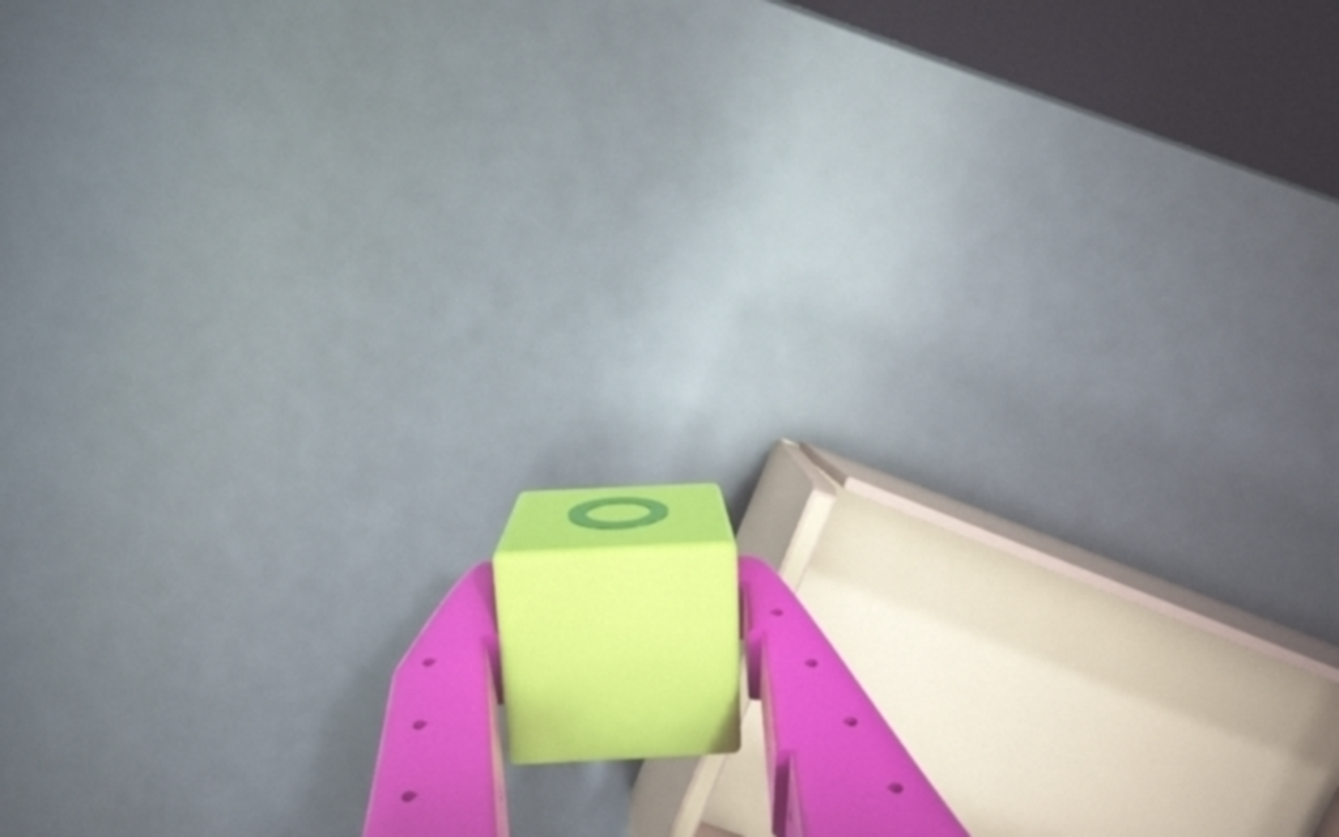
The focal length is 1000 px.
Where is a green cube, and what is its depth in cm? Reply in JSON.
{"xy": [590, 632], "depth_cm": 12.9}
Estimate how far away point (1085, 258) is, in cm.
22.9
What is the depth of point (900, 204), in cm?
22.6
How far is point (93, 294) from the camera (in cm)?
22.3
